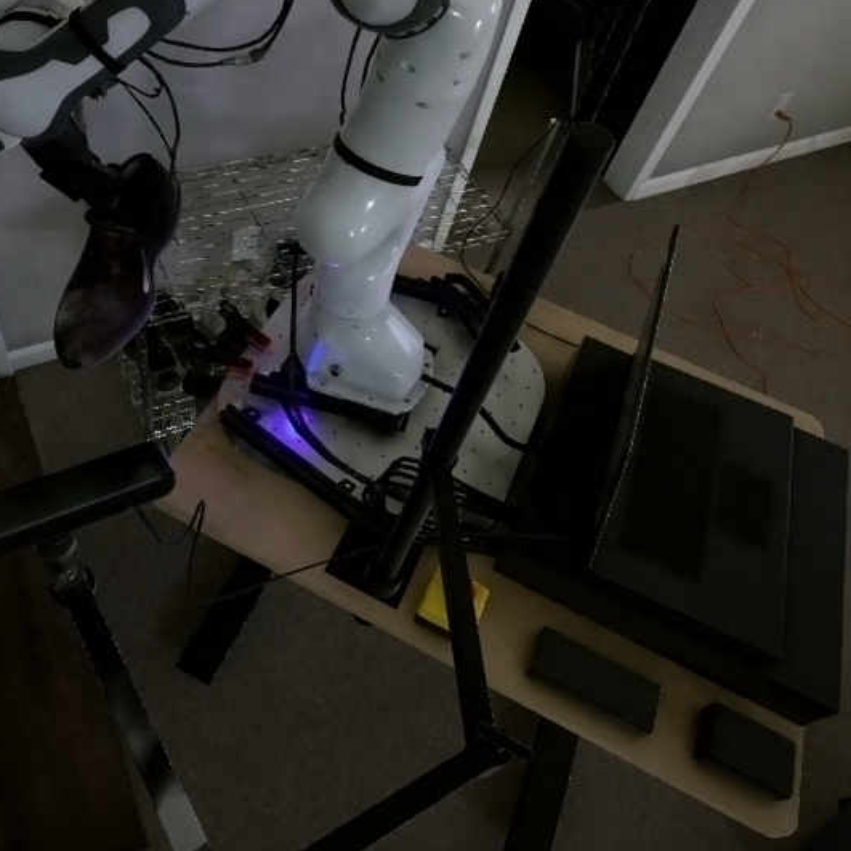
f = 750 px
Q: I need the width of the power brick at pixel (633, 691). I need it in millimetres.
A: 70 millimetres
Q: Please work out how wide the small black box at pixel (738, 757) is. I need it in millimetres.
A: 78 millimetres
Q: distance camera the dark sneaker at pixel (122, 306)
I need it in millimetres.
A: 1021 millimetres
